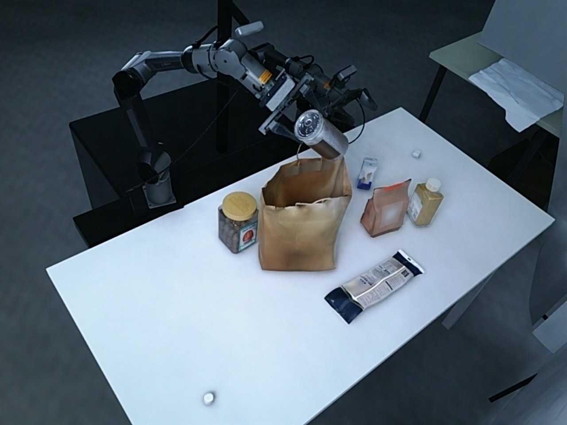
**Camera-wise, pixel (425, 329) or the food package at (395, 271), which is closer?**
The food package at (395, 271)

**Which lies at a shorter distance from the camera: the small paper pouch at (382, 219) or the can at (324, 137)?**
The can

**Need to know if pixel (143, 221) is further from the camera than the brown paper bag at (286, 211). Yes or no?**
Yes

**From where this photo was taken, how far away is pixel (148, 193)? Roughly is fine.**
~137 cm

